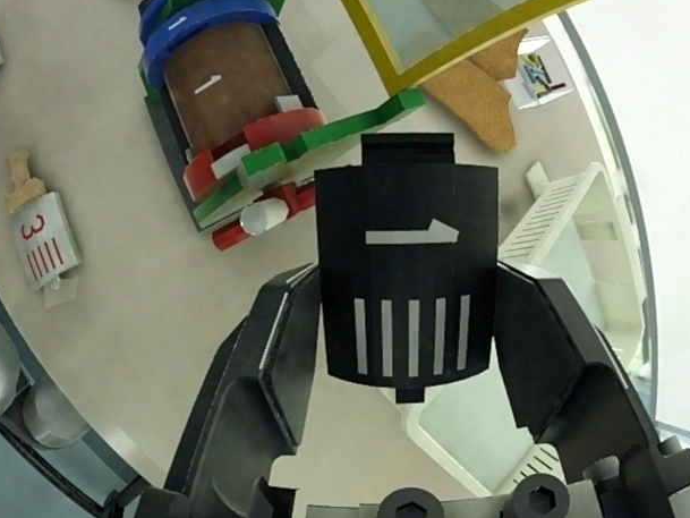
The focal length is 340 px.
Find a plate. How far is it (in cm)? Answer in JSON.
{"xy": [419, 236], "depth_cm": 8.2}
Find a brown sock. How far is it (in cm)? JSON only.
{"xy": [468, 85], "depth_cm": 31.8}
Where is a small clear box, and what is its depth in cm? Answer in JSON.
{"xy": [555, 65], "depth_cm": 37.8}
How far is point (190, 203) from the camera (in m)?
0.222
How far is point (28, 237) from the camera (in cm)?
16.2
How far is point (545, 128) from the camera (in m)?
0.404
